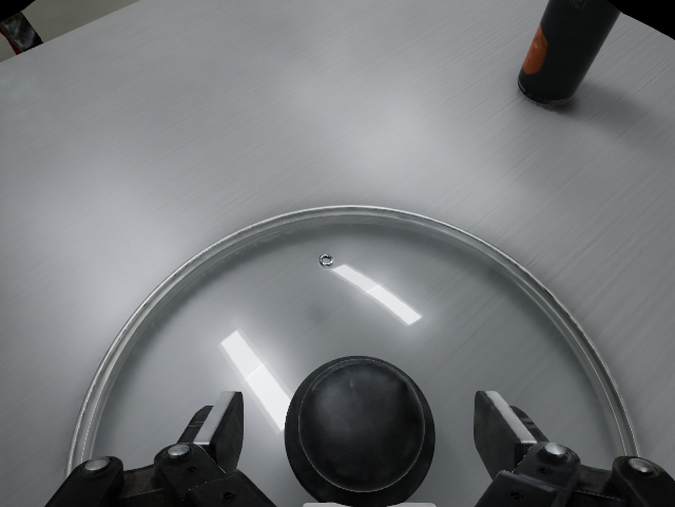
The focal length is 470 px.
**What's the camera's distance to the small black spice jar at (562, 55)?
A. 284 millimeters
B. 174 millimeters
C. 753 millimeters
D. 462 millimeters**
A. 284 millimeters

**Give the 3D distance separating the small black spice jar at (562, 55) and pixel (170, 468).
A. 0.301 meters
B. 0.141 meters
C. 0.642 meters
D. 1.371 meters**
A. 0.301 meters

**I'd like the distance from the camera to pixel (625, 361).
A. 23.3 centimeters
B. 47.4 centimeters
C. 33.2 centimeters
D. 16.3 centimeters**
A. 23.3 centimeters

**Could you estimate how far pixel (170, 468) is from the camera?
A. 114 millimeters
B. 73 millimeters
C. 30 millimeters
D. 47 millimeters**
A. 114 millimeters

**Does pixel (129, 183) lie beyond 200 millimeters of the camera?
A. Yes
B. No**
A. Yes

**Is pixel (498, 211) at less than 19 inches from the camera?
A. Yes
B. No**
A. Yes

